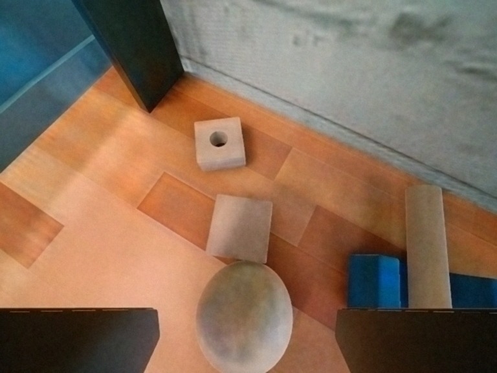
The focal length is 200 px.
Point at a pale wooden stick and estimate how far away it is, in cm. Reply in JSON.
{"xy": [433, 261], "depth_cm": 9.5}
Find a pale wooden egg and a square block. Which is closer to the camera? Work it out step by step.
Pale wooden egg: pixel (263, 316), depth ≈ 7.5 cm
Square block: pixel (234, 158), depth ≈ 12.5 cm
Depths: 7.5 < 12.5
Closer: pale wooden egg
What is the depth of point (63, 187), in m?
0.135
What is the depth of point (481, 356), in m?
0.028
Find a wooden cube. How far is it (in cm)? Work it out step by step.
Location: (233, 225)
Opposite edges: (235, 258), (244, 197)
Size in the image = √((244 - 235)² + (258 - 197)²) = 62 px
Actual size ≈ 2.9 cm
Distance from the camera = focal length × actual size / size in the image = 200 × 2.9 / 62 = 9.4 cm
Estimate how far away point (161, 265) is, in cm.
11.9
